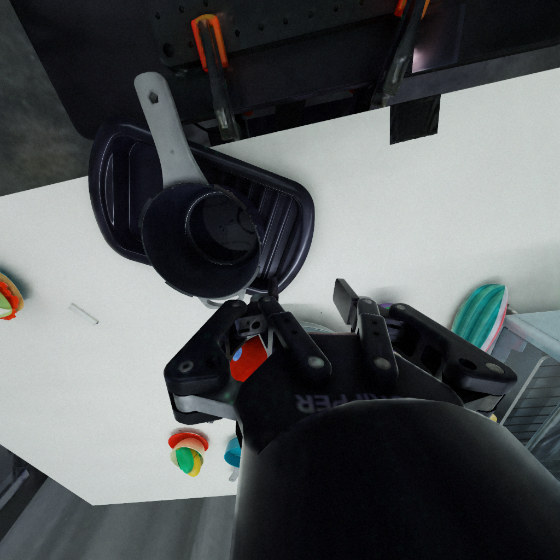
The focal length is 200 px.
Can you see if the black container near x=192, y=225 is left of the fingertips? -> Yep
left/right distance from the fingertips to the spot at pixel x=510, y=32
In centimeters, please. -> 23.3 cm to the right
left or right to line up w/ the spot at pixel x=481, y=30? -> Right
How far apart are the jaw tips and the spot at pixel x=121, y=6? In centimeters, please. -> 34.7 cm
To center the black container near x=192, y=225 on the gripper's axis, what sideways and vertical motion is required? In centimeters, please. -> 13.1 cm to the left / 3.4 cm up
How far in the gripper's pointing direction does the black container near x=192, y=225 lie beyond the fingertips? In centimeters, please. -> 11.5 cm
